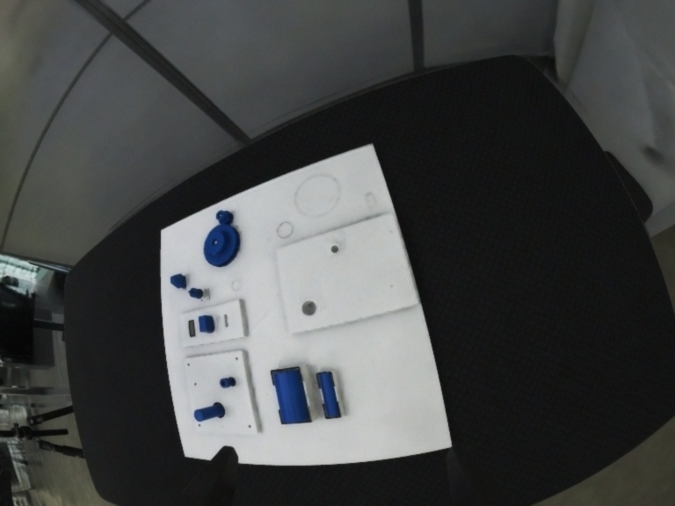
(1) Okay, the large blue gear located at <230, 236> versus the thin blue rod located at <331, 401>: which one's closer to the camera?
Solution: Going with the thin blue rod.
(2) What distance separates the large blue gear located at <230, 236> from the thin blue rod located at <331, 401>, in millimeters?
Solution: I get 253 millimeters.
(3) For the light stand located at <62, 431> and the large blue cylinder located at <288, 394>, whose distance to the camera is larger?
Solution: The light stand is farther.
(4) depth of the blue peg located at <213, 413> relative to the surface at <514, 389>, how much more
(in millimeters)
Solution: It's 56 millimeters deeper.
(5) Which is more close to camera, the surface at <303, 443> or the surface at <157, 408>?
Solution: It's the surface at <303, 443>.
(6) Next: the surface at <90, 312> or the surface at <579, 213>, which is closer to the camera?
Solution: That would be the surface at <579, 213>.
